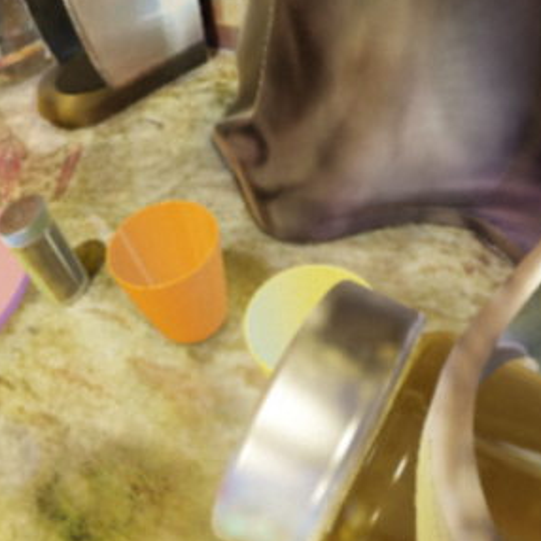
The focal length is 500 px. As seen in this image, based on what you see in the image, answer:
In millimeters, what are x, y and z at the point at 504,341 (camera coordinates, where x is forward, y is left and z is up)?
(61, -31, -9)

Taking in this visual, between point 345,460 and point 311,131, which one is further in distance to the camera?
point 311,131

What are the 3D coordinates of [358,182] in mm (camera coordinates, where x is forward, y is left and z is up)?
(380, -67, 69)

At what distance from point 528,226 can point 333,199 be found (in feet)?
0.57

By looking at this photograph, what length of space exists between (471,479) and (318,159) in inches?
14.65

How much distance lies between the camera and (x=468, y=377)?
4.1 centimetres

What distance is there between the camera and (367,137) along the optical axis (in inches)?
14.07

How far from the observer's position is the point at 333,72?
0.37 meters

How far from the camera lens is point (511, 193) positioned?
390 mm

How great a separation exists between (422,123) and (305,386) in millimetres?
335

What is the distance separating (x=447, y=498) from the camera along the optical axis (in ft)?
0.11

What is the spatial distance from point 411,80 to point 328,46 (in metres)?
0.08

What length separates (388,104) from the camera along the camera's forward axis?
1.118ft

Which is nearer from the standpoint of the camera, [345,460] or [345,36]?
[345,460]

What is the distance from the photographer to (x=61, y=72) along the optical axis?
651mm

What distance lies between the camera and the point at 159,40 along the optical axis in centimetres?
58.2

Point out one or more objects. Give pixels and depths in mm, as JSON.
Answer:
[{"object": "plastic cup", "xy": [163, 241], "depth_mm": 366}]

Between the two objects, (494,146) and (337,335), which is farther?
(494,146)
